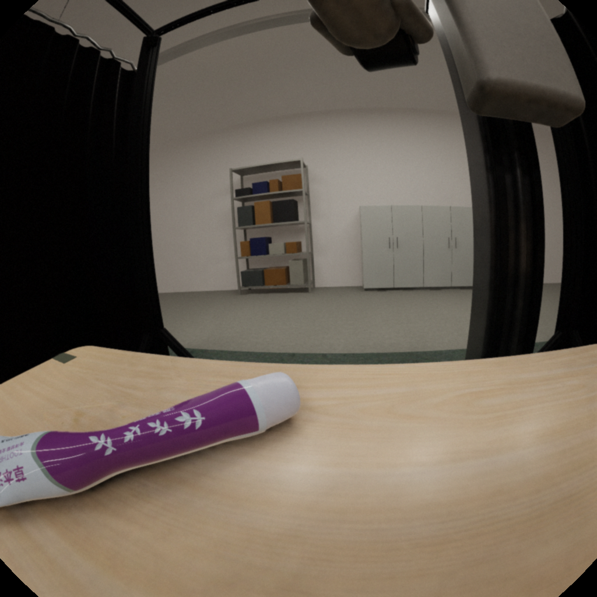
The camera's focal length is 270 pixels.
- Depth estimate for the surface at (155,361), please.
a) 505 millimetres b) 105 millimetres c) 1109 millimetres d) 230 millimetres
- d)
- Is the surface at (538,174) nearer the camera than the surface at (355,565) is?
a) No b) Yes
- a)
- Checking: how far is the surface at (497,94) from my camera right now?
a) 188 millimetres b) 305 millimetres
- a)
